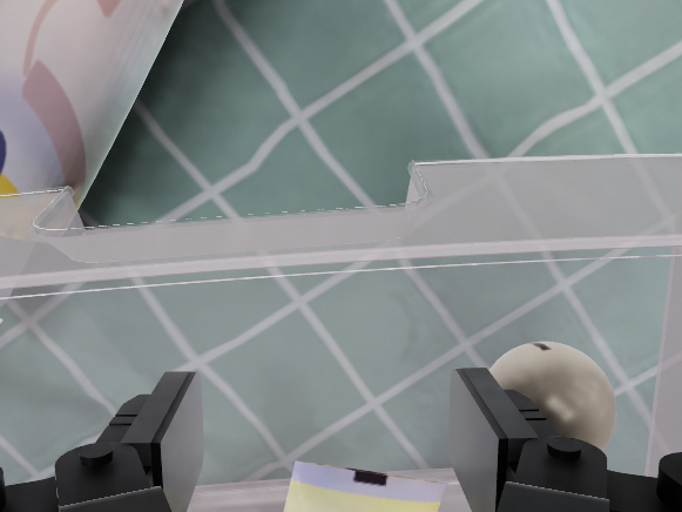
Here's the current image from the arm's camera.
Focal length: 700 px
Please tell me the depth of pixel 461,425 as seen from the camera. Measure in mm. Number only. 140
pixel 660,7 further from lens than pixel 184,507 yep
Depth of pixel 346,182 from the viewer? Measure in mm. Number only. 224
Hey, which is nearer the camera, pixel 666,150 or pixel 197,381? pixel 197,381
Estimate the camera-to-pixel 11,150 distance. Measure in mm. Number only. 166
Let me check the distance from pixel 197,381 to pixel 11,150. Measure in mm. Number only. 75
